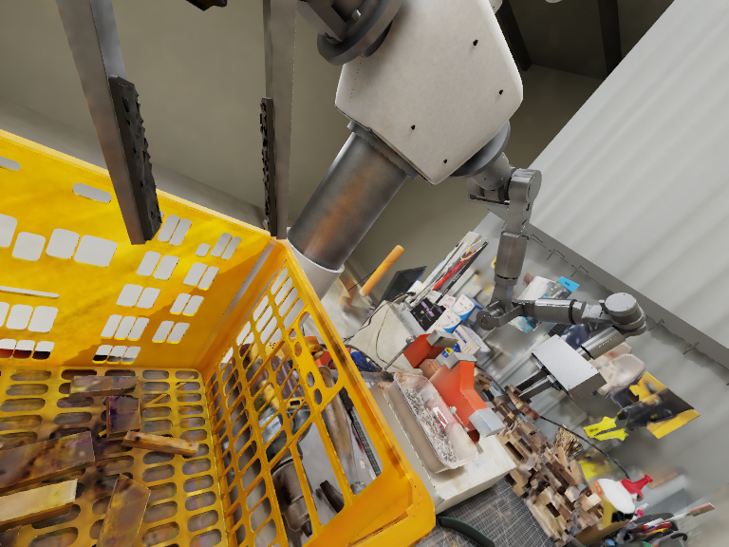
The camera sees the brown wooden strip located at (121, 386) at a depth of 13.4 inches.
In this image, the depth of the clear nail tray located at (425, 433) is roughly 17.8 inches.
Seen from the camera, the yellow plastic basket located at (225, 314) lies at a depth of 15.4 inches.
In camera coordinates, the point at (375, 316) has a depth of 58.6 inches.
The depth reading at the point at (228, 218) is 12.7 inches.
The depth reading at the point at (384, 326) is 56.4 inches.
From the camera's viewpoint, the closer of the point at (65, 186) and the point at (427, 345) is the point at (65, 186).
